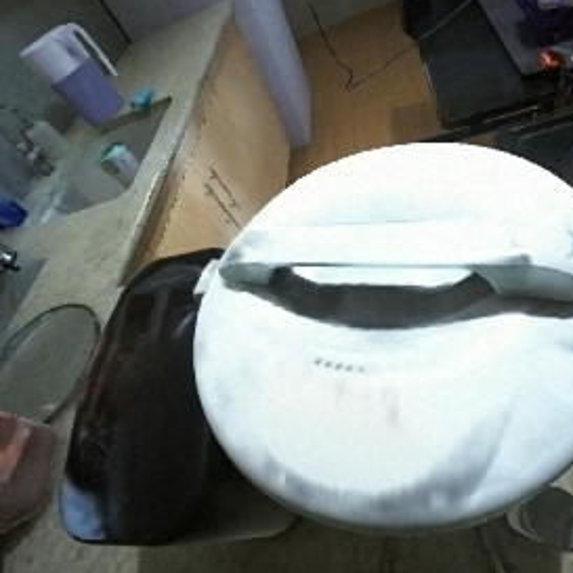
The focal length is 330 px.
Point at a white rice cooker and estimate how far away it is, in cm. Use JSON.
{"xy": [464, 265], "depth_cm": 14.7}
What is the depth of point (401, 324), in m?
0.179
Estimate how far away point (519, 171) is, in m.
0.199
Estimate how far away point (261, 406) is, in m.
0.167
